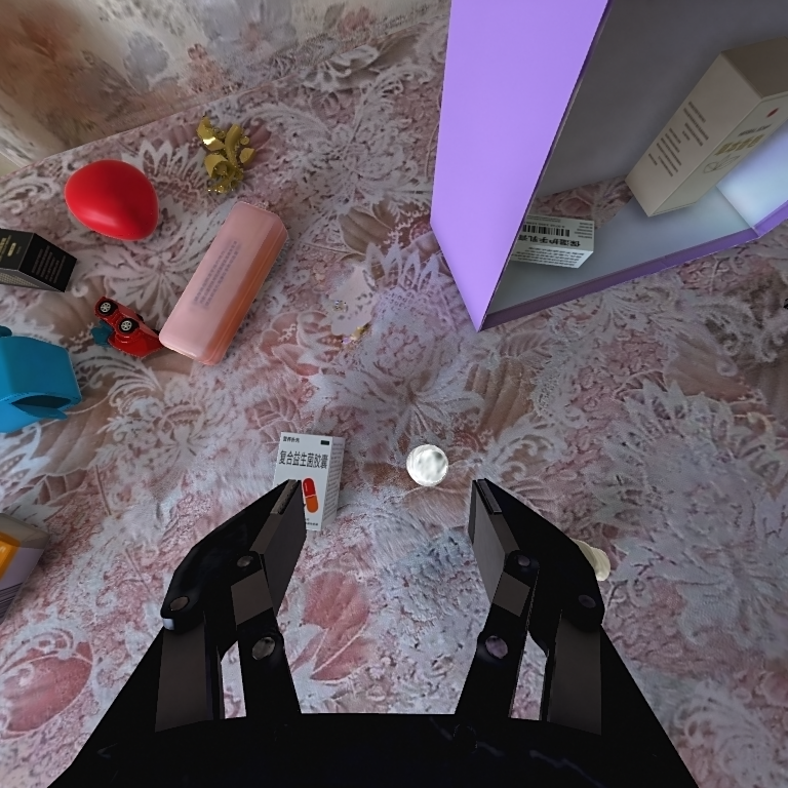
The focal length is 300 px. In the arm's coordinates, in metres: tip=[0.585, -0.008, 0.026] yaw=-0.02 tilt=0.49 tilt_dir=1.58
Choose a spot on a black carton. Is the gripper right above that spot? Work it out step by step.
Black carton: pixel (18, 267)
Where the gripper would land: (392, 476)
Error right in the image ≈ -0.324 m
Error up in the image ≈ 0.178 m
Image right, in the arm's axes = (cos(yaw), sin(yaw)) = (cos(-0.02), sin(-0.02)) = (1.000, -0.020)
Image up, in the arm's axes = (-sin(yaw), cos(yaw)) = (0.020, 1.000)
Move = error right × image right + error up × image up = -0.324 × (1.000, -0.020) + 0.178 × (0.020, 1.000) = (-0.320, 0.184) m
New position = tip + move = (0.585, -0.008) + (-0.320, 0.184) = (0.265, 0.176) m
Length of the move = √((-0.320)² + 0.184²) = 0.369 m
Lined up (within 0.02 m)? 0.369 ≥ 0.02, so no
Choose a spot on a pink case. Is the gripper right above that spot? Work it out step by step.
Pink case: pixel (257, 245)
Where the gripper would land: (392, 476)
Error right in the image ≈ -0.121 m
Error up in the image ≈ 0.201 m
Image right, in the arm's axes = (cos(yaw), sin(yaw)) = (cos(-0.02), sin(-0.02)) = (1.000, -0.020)
Image up, in the arm's axes = (-sin(yaw), cos(yaw)) = (0.020, 1.000)
Move = error right × image right + error up × image up = -0.121 × (1.000, -0.020) + 0.201 × (0.020, 1.000) = (-0.117, 0.203) m
New position = tip + move = (0.585, -0.008) + (-0.117, 0.203) = (0.468, 0.195) m
Length of the move = √((-0.117)² + 0.203²) = 0.234 m
Lined up (within 0.02 m)? 0.234 ≥ 0.02, so no
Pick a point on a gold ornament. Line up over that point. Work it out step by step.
Gold ornament: pixel (222, 167)
Where the gripper would land: (392, 476)
Error right in the image ≈ -0.172 m
Error up in the image ≈ 0.302 m
Image right, in the arm's axes = (cos(yaw), sin(yaw)) = (cos(-0.02), sin(-0.02)) = (1.000, -0.020)
Image up, in the arm's axes = (-sin(yaw), cos(yaw)) = (0.020, 1.000)
Move = error right × image right + error up × image up = -0.172 × (1.000, -0.020) + 0.302 × (0.020, 1.000) = (-0.166, 0.305) m
New position = tip + move = (0.585, -0.008) + (-0.166, 0.305) = (0.419, 0.297) m
Length of the move = √((-0.166)² + 0.305²) = 0.347 m
Already lined up (within 0.02 m)? 0.347 ≥ 0.02, so no
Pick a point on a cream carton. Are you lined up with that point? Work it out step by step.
Cream carton: pixel (667, 184)
Where the gripper would land: (392, 476)
Error right in the image ≈ 0.250 m
Error up in the image ≈ 0.259 m
Image right, in the arm's axes = (cos(yaw), sin(yaw)) = (cos(-0.02), sin(-0.02)) = (1.000, -0.020)
Image up, in the arm's axes = (-sin(yaw), cos(yaw)) = (0.020, 1.000)
Move = error right × image right + error up × image up = 0.250 × (1.000, -0.020) + 0.259 × (0.020, 1.000) = (0.255, 0.254) m
New position = tip + move = (0.585, -0.008) + (0.255, 0.254) = (0.840, 0.246) m
Length of the move = √(0.255² + 0.254²) = 0.360 m
Lined up (within 0.02 m)? 0.360 ≥ 0.02, so no
